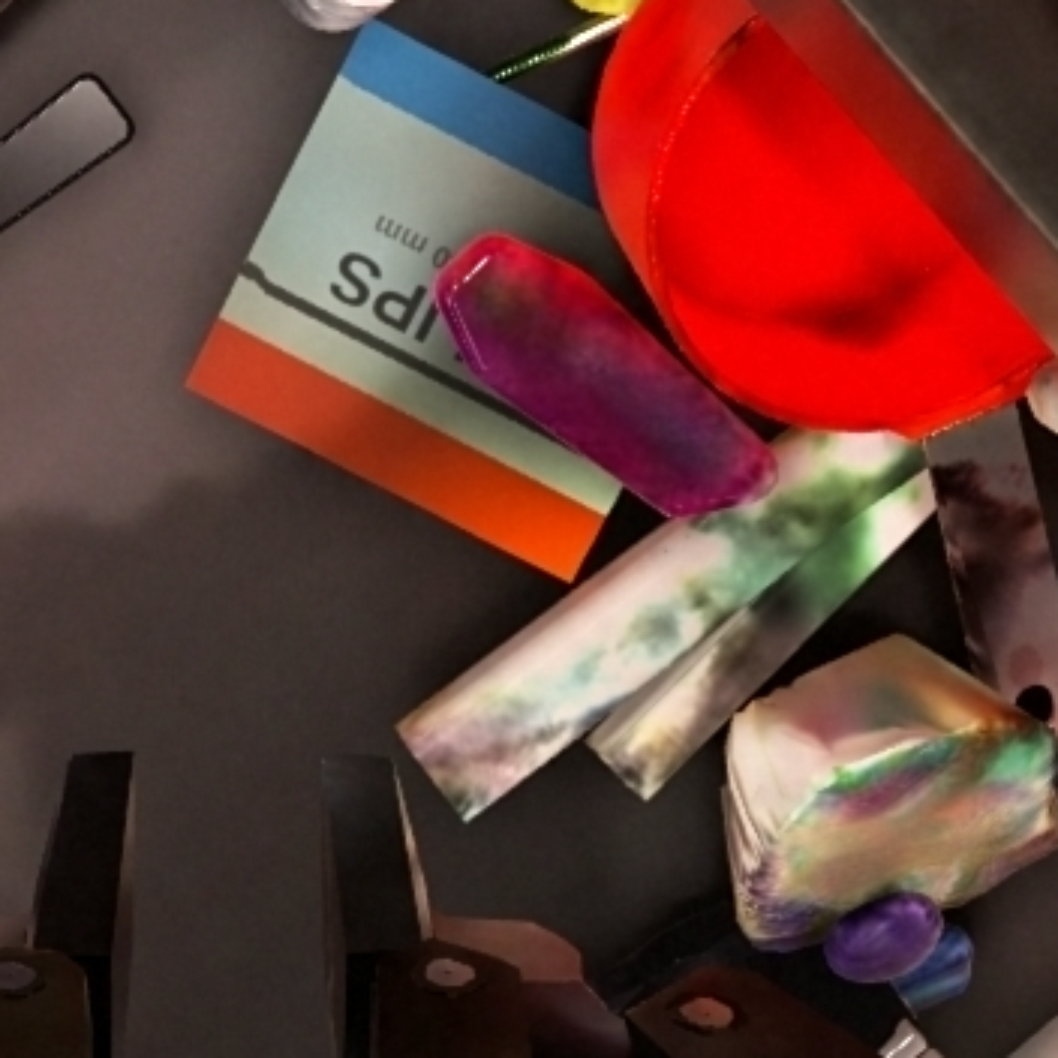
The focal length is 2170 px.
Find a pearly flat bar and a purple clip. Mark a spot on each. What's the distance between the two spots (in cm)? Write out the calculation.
Pearly flat bar: at (734, 587), depth ≈ 35.0 cm
Purple clip: at (671, 461), depth ≈ 32.9 cm
Gap across the image ≈ 2.6 cm
Depth gap = 35.0 - 32.9 = 2.1 cm
Total distance = √(gap across the image² + depth gap²) = √(2.6² + 2.1²) = 3.3 cm
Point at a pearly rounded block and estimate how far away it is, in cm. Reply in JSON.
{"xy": [852, 855], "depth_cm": 34.0}
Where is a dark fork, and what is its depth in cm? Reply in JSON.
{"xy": [73, 133], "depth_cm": 35.4}
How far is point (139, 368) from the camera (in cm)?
36.2
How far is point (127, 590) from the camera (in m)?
0.367
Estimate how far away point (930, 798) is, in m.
0.328
